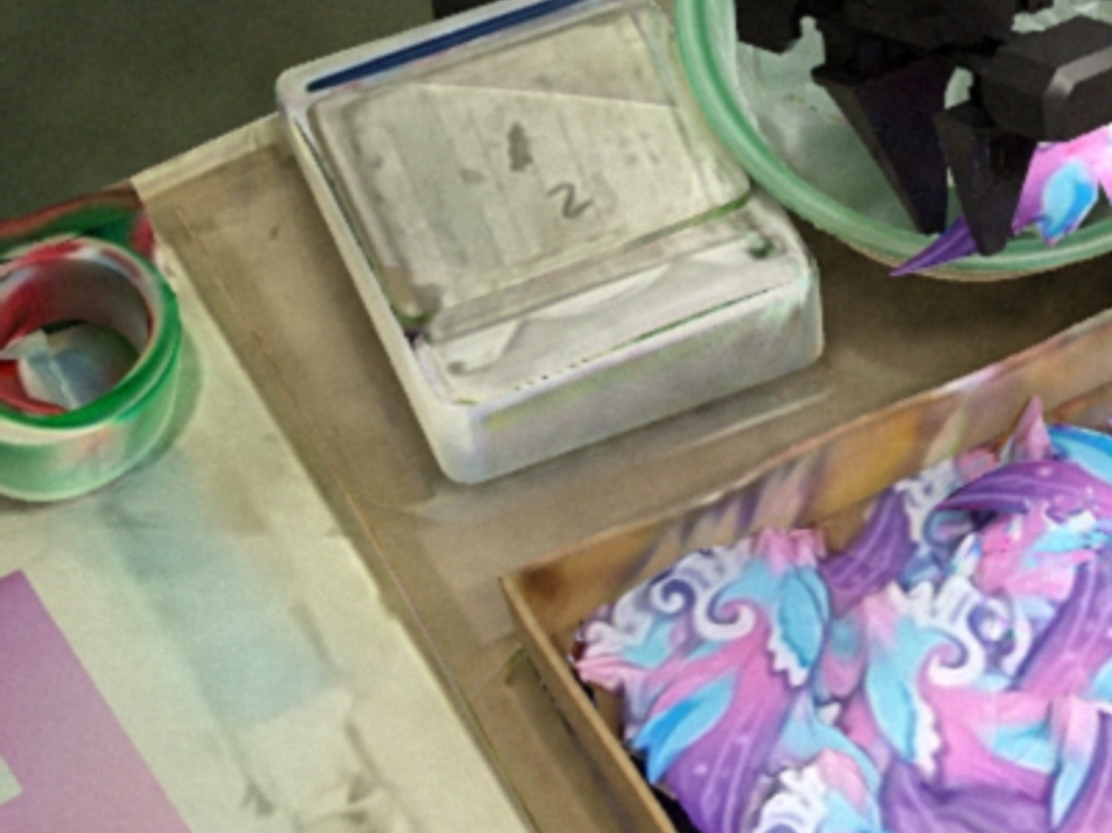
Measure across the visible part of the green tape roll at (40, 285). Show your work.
True size ≈ 12.9 cm
Edges: (90, 192), (90, 490)
Apparent size = 490 - 192 = 298 px
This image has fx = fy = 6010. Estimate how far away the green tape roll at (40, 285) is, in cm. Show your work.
Depth = focal length × true size / apparent size = 6010 × 12.9 / 298 = 260.2 cm
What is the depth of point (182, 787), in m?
2.506
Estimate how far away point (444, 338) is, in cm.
254.3
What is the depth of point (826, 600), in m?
2.518
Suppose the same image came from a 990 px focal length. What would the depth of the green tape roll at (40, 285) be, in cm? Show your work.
Depth = focal length × true size / apparent size = 990 × 12.9 / 298 = 42.9 cm
